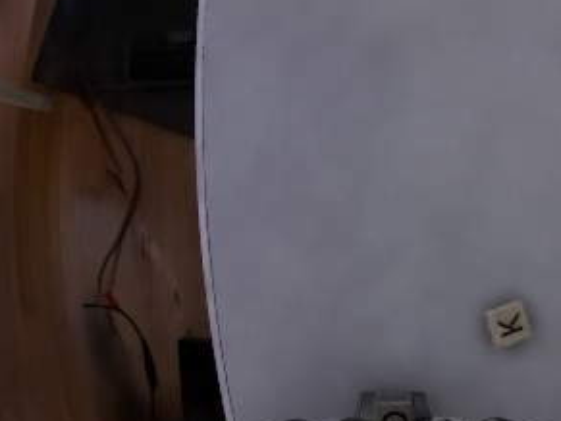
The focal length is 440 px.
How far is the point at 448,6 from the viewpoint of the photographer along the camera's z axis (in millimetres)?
191

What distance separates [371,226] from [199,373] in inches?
25.33

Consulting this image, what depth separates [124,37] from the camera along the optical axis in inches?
36.31

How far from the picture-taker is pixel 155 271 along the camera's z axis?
2.970 feet

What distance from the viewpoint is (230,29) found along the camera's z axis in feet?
0.712

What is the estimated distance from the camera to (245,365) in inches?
8.47

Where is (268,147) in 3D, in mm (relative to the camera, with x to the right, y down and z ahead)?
(-6, -30, 211)

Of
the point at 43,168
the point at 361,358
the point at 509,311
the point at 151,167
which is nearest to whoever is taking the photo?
the point at 509,311

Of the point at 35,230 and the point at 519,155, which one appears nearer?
the point at 519,155

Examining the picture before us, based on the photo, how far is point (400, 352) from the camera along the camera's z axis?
0.647 ft

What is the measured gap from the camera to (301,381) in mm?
208

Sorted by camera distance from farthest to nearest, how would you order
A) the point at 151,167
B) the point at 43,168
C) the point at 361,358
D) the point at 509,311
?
the point at 43,168
the point at 151,167
the point at 361,358
the point at 509,311

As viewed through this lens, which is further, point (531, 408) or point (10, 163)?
point (10, 163)

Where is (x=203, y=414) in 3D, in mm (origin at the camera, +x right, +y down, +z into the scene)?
(-153, 361, 737)

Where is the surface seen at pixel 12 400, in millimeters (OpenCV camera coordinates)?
(-781, 524, 1026)

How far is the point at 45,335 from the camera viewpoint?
3.227 ft

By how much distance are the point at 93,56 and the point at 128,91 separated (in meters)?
0.146

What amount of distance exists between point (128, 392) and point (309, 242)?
2.977 feet

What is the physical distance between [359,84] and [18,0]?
126.4 centimetres

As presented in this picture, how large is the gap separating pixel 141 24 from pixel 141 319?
0.639m

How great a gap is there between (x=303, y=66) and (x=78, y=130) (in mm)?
899

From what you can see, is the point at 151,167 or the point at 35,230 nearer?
the point at 151,167

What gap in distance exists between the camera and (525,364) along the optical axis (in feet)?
0.599
